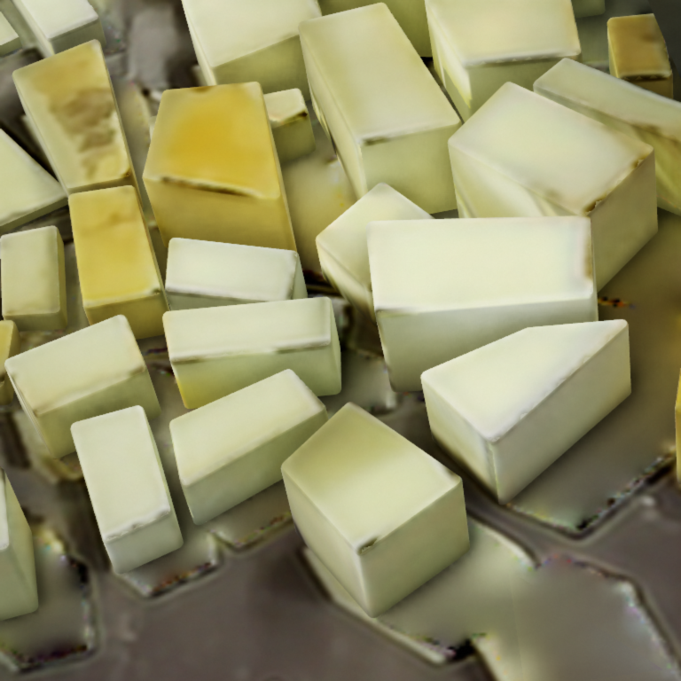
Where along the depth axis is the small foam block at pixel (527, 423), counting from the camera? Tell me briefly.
The depth is 520 mm.
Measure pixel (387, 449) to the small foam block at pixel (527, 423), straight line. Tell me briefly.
Just about 32 mm.
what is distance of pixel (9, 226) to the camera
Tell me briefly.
602 mm or so.
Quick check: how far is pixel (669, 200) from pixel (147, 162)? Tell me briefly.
That's roughly 128 mm.
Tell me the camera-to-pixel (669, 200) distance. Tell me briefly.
I'd say 574 mm.
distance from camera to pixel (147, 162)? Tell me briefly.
Its depth is about 573 mm.
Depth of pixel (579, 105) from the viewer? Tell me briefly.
About 566 mm from the camera.
